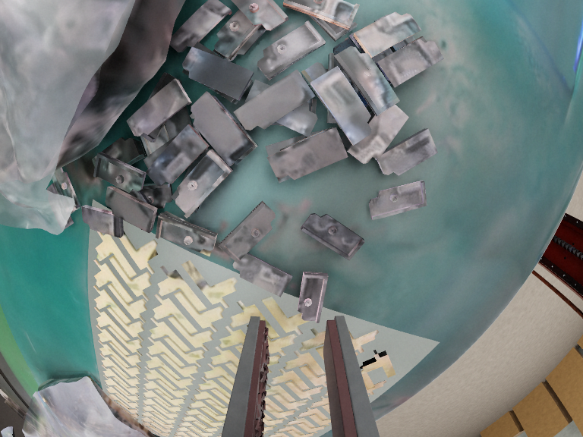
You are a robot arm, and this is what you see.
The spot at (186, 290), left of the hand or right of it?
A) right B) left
B
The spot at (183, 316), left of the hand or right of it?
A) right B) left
B
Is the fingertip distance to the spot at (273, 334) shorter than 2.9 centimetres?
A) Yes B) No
A
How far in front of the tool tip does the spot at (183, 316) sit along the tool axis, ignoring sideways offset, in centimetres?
1.0 centimetres
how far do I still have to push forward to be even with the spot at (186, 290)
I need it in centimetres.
1.0 centimetres
